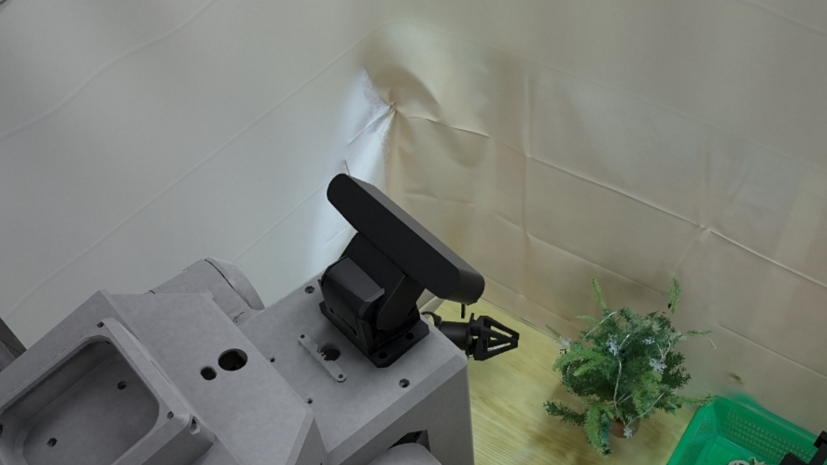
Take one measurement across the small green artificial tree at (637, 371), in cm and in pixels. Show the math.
Physical size ≈ 27.9 cm
Endpoints: (600, 456), (663, 315)
Size in the image = √((663 − 600)² + (456 − 315)²) = 154 px
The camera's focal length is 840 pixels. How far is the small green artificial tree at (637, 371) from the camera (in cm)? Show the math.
Distance from the camera = focal length × physical size ÷ size in the image = 840 × 27.9 ÷ 154 = 152.2 cm
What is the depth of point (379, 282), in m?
0.735
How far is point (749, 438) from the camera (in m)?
1.652
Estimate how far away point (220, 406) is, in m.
0.654
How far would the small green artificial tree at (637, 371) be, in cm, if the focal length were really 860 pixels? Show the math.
Distance from the camera = focal length × physical size ÷ size in the image = 860 × 27.9 ÷ 154 = 155.8 cm
